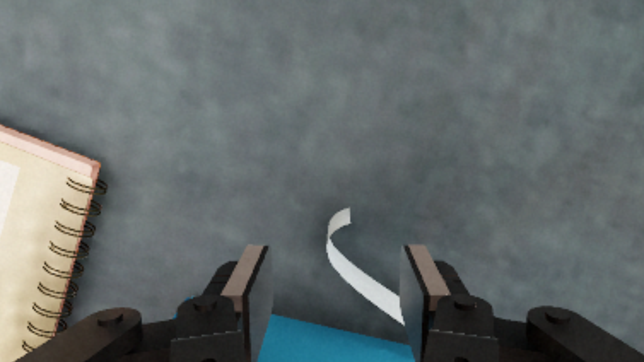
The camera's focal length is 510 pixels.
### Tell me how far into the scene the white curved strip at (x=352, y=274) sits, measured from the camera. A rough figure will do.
7 inches

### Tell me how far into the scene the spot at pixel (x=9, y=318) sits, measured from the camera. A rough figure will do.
8 inches

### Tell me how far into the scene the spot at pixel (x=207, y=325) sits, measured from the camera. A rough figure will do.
4 inches

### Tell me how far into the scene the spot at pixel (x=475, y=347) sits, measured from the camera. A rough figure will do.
3 inches

